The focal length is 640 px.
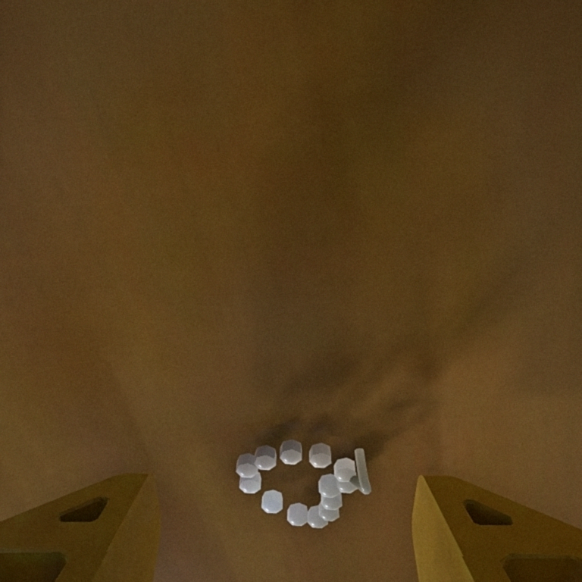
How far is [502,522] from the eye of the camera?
0.084m

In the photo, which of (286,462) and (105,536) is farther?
(286,462)

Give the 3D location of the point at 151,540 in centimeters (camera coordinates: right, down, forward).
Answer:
(-2.1, 3.8, 9.8)

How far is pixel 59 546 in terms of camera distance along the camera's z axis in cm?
7.7

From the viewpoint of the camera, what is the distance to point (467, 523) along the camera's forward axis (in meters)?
0.081

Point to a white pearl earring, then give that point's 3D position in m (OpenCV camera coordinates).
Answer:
[316,514], at (0.005, 0.042, 0.120)

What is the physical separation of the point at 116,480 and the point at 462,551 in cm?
4.9

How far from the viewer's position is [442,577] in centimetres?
8.4

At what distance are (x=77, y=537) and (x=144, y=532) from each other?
0.053 feet

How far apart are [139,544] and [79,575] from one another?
1.9cm

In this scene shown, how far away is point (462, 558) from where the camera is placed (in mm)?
74

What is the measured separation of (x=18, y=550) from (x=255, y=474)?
0.150ft

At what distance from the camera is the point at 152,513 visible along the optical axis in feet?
0.320

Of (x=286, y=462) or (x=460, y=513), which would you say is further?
(x=286, y=462)

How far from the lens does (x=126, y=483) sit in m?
0.091

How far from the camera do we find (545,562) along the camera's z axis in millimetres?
75

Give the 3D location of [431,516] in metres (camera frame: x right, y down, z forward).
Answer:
(0.020, 0.032, 0.089)
